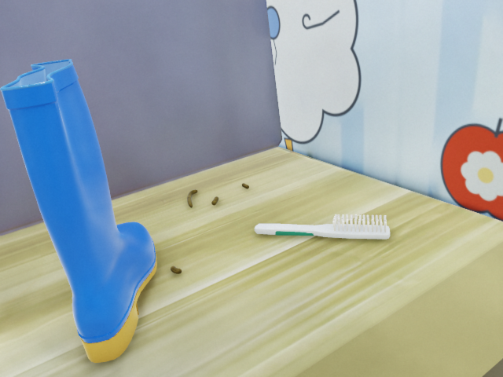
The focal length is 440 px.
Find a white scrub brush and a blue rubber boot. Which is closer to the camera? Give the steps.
White scrub brush: at (339, 230), depth ≈ 58.3 cm
Blue rubber boot: at (75, 197), depth ≈ 34.8 cm
Comparison: 34.8 < 58.3
Answer: blue rubber boot
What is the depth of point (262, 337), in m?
0.429
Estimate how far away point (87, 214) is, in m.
0.371
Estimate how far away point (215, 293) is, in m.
0.504
